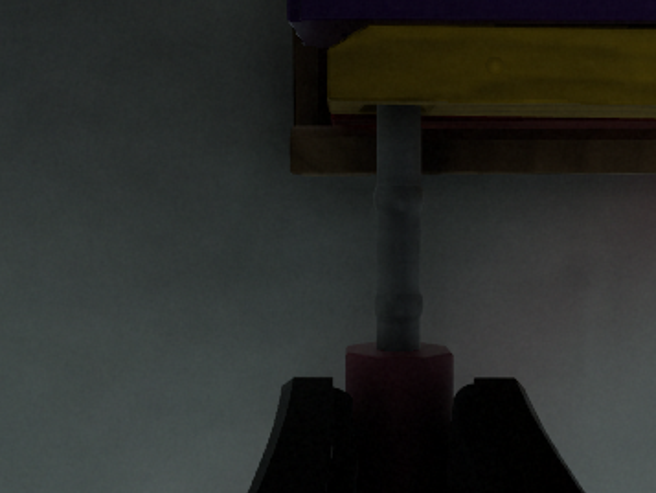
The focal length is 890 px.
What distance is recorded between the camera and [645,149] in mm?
110

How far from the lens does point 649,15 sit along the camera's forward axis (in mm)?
83

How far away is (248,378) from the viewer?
140 millimetres

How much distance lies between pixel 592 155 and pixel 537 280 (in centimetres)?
3.2

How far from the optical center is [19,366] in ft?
0.460

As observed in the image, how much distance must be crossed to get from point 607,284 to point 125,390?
3.04 inches

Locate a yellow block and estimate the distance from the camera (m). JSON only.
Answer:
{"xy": [502, 80], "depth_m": 0.085}

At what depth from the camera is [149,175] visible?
138mm

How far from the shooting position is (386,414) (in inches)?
3.44

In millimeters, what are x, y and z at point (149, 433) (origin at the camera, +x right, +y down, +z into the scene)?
(-28, 29, 141)

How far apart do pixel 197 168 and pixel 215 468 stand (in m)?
0.047

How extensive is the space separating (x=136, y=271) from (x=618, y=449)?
0.265ft

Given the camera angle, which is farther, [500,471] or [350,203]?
[350,203]

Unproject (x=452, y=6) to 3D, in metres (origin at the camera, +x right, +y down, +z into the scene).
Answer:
(0.012, -0.023, 0.084)

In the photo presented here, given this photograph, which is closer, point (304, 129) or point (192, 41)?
point (304, 129)

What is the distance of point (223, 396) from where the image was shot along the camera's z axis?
140mm

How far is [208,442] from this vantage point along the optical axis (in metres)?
0.141

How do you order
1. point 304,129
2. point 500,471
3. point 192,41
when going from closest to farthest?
point 500,471 < point 304,129 < point 192,41
